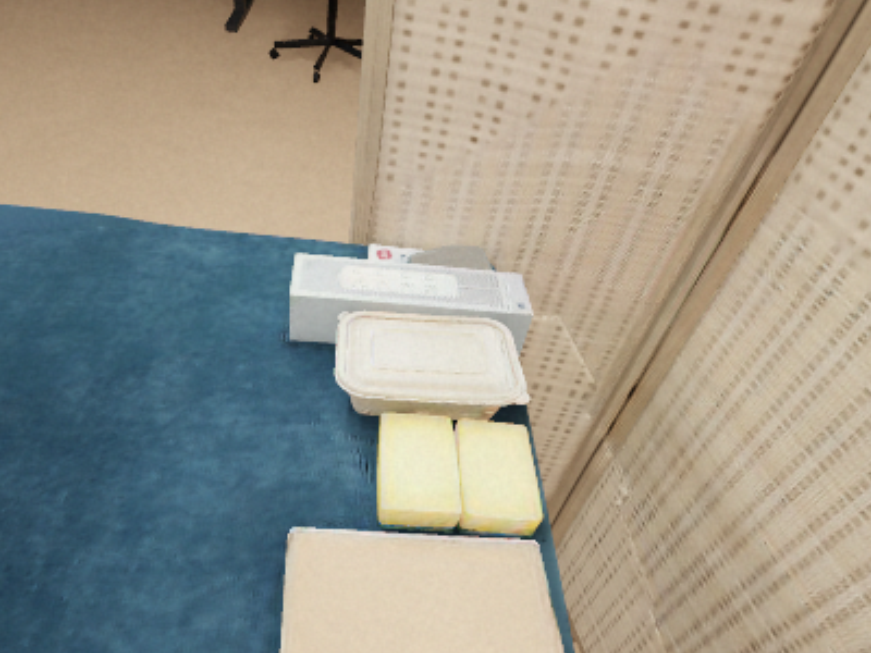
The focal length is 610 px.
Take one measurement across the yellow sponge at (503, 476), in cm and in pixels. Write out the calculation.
Actual span: about 7.0 cm
Edges: (459, 479), (535, 475)
Span in the image = sqrt((535 - 459)^2 + (479 - 475)^2) = 76 px
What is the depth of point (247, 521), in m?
0.51
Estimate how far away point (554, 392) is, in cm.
97.3
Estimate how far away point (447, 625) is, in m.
0.45
